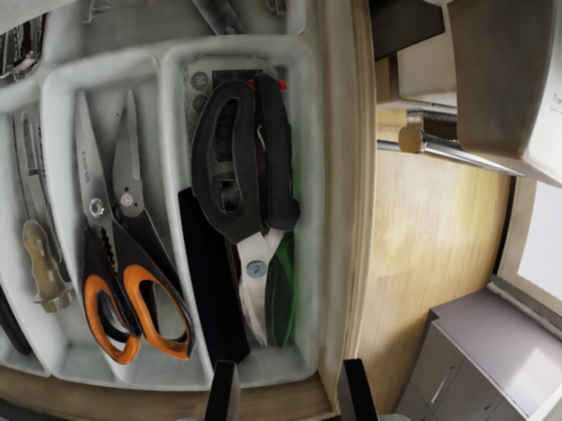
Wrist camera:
straight-line distance the green knife at pixel (x=282, y=259) to the orange handled scissors at pixel (x=91, y=179): 161mm.
camera depth of the green knife at pixel (x=282, y=259): 220mm.
depth of the black handled poultry shears at pixel (x=268, y=129): 167mm.
depth reading for the utensil at pixel (x=50, y=282): 170mm.
nearer the camera, the spot at pixel (x=162, y=118) or the spot at pixel (x=437, y=314): The spot at pixel (x=162, y=118).
closest between the spot at pixel (x=224, y=15) and the spot at pixel (x=207, y=394): The spot at pixel (x=224, y=15).
sensor-to-spot at pixel (x=271, y=232) distance: 203mm.
the spot at pixel (x=402, y=245)/the spot at pixel (x=203, y=289) farther from lens: The spot at pixel (x=402, y=245).
